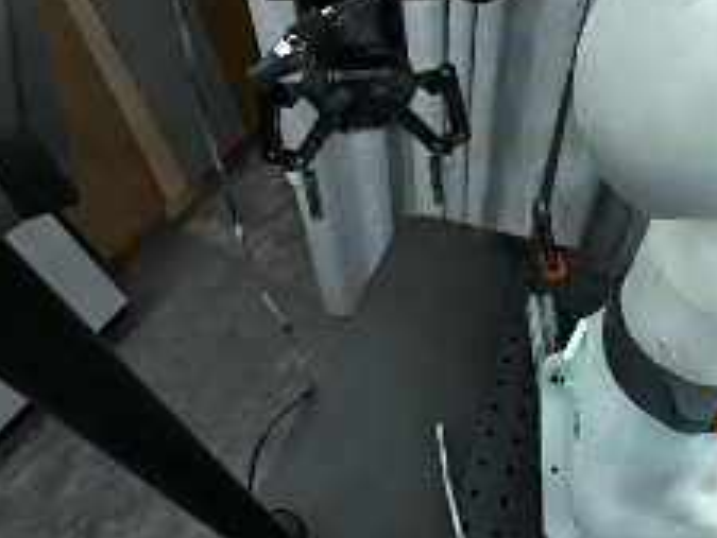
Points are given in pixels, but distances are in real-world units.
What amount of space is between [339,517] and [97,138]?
4.689ft

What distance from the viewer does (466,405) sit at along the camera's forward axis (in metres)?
0.479

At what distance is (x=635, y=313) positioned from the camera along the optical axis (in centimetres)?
28.4

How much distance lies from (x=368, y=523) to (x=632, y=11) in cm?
42.9

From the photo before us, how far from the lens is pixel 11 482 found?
1531 millimetres

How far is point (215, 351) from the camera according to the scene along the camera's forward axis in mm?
1647

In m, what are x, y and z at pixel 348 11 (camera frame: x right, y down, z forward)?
(0.001, -0.103, 0.196)

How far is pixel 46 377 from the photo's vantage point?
200 mm

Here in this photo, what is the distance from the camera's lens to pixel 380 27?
32.9 centimetres

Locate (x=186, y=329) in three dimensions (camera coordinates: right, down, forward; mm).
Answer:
(-447, 167, 1712)

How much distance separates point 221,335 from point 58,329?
1.513 metres

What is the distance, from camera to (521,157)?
893 millimetres

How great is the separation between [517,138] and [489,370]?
56.9 centimetres

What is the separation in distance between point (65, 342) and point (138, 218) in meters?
1.697

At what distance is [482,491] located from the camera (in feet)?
1.366

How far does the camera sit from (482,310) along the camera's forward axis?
540mm

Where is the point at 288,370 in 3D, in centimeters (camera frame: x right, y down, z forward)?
(-14.7, 28.3, 156.3)
